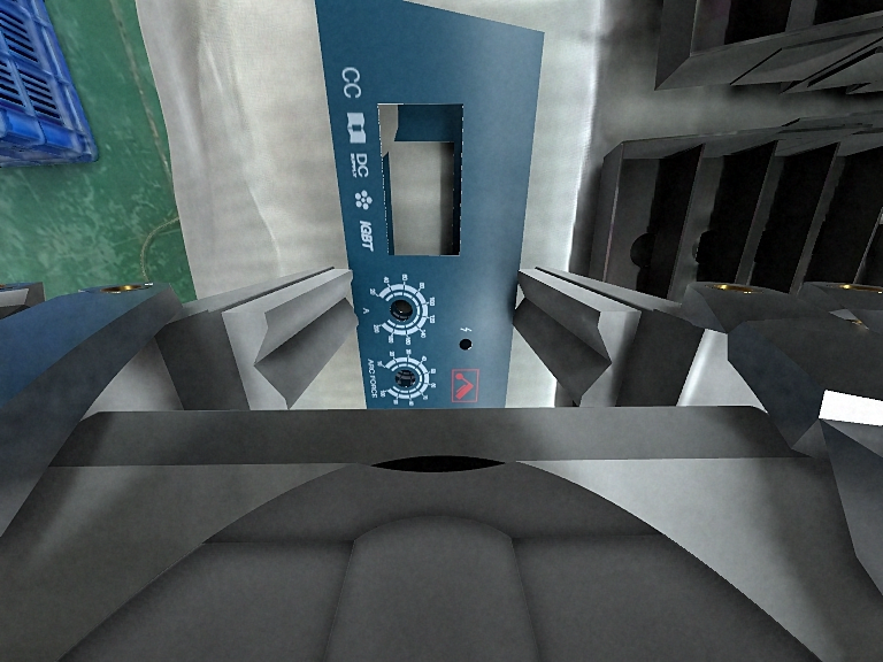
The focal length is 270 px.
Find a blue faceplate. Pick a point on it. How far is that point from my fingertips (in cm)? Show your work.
Where the fingertips would meet: at (435, 292), depth ≈ 10.9 cm
Blue faceplate: at (460, 297), depth ≈ 10.1 cm
Forward = object depth − fingertip depth = 10.1 − 10.9 = -0.8 cm
Right of the fingertips ≈ 1.0 cm
Down from the fingertips ≈ 0.2 cm
Straight-line distance = √(forward² + right² + down²) = √((-0.8)² + 1.0² + 0.2²) = 1.3 cm
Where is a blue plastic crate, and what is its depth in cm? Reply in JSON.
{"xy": [18, 133], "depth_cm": 61.5}
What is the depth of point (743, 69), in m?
0.082
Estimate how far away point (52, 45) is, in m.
0.676
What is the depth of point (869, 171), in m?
0.107
